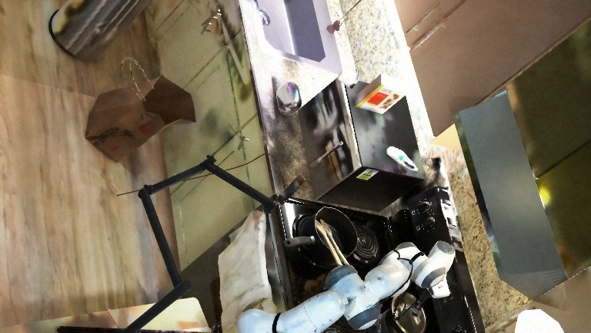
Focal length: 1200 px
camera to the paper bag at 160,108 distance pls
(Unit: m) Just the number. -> 5.44
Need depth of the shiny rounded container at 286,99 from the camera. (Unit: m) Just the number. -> 4.88
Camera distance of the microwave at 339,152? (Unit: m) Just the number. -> 4.70
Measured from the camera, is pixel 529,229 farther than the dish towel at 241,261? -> No
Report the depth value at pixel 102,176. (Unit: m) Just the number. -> 5.33
